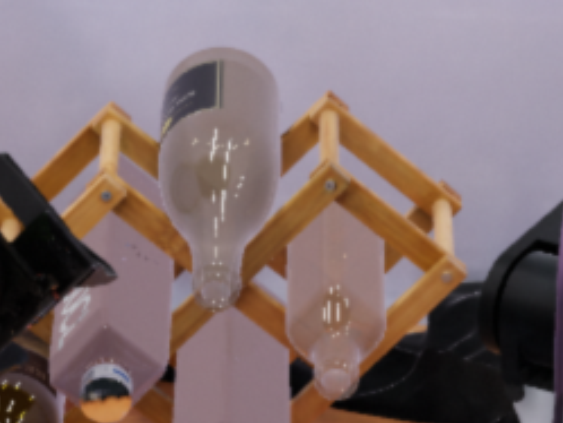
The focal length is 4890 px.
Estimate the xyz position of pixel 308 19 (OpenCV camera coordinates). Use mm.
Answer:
(20, -140, 3557)

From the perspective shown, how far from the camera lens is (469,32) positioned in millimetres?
3535

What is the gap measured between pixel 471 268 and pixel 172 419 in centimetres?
34.1

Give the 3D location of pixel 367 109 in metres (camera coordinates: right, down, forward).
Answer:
(0.063, -0.074, 3.577)

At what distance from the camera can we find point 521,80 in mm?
3542

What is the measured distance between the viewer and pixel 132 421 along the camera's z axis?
3.492 m

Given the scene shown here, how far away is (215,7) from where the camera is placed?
3568 millimetres

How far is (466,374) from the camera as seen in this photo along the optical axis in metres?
3.482

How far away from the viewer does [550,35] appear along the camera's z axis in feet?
11.557

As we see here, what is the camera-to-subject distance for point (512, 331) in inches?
107.75

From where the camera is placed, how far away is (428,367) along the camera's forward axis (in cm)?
349.9
